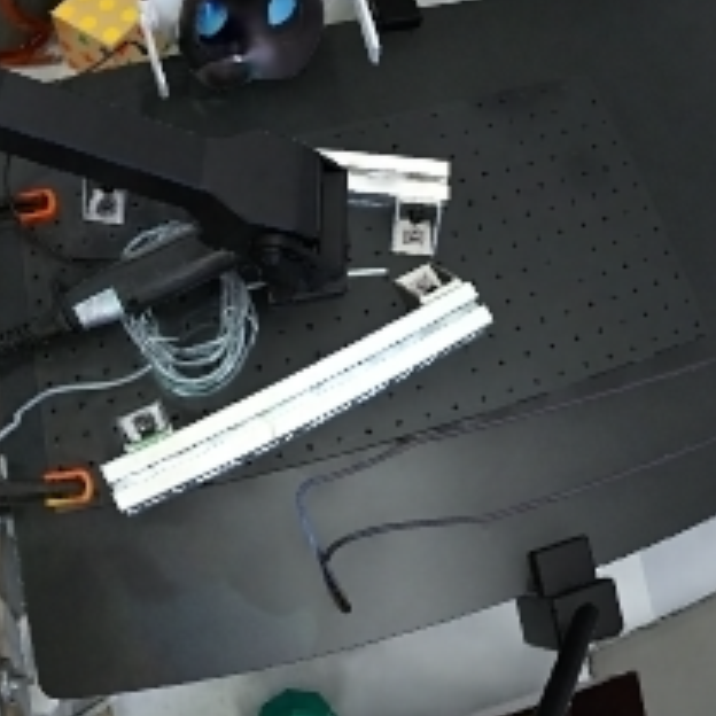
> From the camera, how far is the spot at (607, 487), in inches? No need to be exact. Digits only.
26
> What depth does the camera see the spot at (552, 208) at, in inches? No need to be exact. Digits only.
28
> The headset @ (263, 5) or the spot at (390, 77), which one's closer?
headset @ (263, 5)
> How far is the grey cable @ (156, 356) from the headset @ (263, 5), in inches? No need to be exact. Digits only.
13
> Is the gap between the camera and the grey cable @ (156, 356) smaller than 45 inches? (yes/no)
Yes
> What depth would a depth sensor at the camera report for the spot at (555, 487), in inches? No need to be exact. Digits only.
25
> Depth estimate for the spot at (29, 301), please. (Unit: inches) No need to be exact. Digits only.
25
